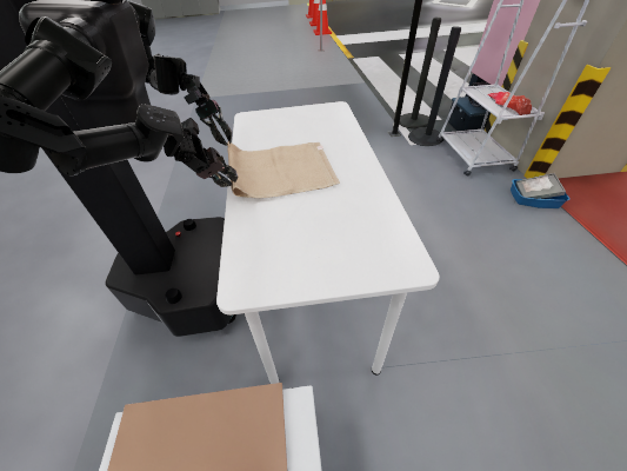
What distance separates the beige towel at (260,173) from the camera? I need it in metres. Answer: 1.16 m
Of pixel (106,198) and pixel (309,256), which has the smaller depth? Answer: Pixel (309,256)
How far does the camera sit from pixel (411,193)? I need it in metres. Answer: 2.35 m
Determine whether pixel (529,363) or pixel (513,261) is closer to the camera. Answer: Pixel (529,363)
